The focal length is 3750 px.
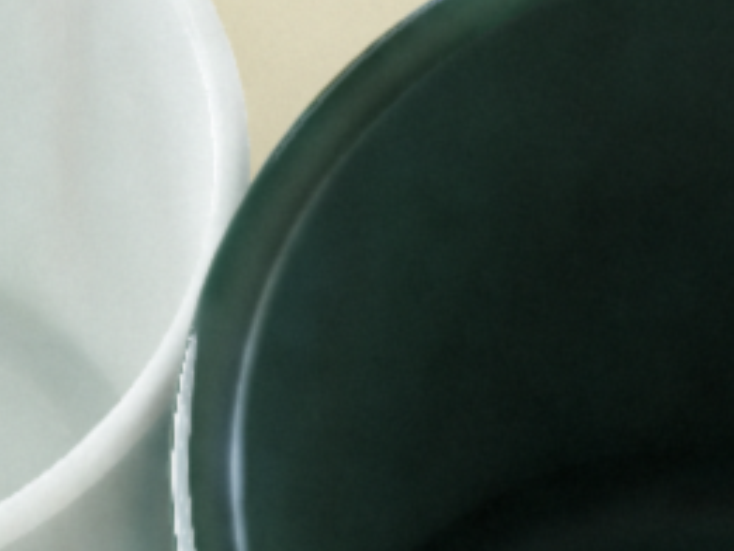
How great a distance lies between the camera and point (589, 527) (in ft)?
1.186

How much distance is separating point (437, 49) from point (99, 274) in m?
0.070

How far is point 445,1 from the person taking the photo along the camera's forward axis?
0.288 metres

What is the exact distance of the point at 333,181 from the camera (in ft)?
0.931

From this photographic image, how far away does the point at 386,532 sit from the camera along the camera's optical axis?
343 millimetres

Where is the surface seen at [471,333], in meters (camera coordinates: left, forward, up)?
(-0.009, 0.324, -0.005)

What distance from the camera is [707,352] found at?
0.344 m

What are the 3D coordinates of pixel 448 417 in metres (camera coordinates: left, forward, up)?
(-0.007, 0.334, -0.013)

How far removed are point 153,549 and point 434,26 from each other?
0.049m

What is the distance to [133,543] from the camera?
0.966 feet

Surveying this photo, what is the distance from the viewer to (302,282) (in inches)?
11.26

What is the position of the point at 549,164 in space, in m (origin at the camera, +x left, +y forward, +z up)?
(-0.015, 0.309, 0.009)

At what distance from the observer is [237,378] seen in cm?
27.3

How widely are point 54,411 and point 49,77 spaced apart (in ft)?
0.155

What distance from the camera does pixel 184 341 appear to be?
28.2 cm
